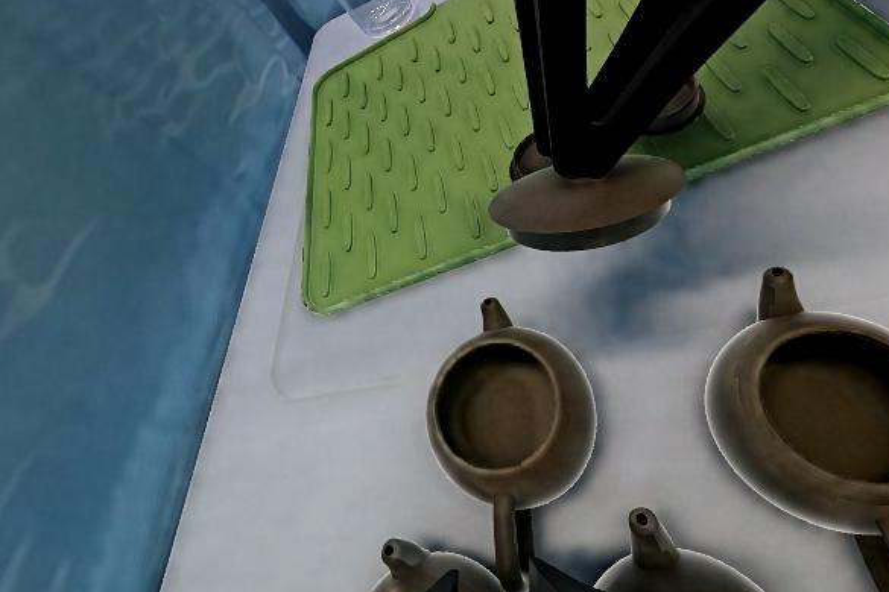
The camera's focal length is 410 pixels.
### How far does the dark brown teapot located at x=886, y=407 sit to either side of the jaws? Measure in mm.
154mm to the right, roughly.

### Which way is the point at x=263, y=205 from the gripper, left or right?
The point at x=263, y=205? left.

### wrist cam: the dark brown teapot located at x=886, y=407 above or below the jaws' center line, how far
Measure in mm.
The dark brown teapot located at x=886, y=407 is 42mm up.

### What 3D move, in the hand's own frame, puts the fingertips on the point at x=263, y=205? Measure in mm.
Shift 210mm to the left, 179mm up and 265mm forward.

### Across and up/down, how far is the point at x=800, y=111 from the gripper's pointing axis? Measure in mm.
The in-plane displacement from the gripper axis to the point at x=800, y=111 amounts to 177mm to the right and 190mm up.

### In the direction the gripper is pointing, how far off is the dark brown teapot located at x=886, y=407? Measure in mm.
The dark brown teapot located at x=886, y=407 is 37mm ahead.

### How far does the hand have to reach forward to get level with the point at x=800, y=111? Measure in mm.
About 94mm.

